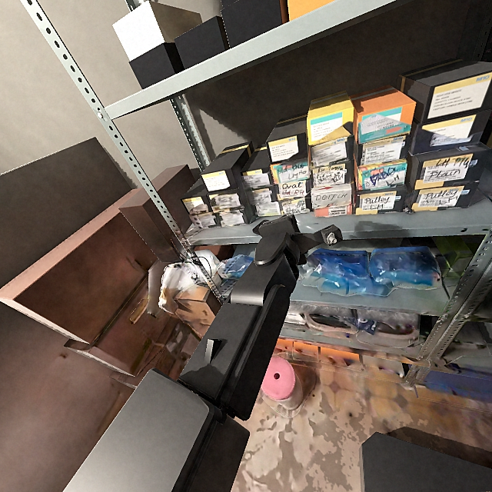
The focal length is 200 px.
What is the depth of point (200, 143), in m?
0.902
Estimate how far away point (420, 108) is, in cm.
45.4
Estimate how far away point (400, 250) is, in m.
0.767
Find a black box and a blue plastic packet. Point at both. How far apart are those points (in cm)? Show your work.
Black box: at (460, 171), depth ~ 46.2 cm
Blue plastic packet: at (395, 262), depth ~ 73.4 cm
Offset in the image plane ~ 23.9 cm
Depth offset = 73.4 - 46.2 = 27.2 cm
Straight-line distance = sqrt(offset in the image plane**2 + depth offset**2) = sqrt(23.9**2 + 27.2**2) = 36.2 cm
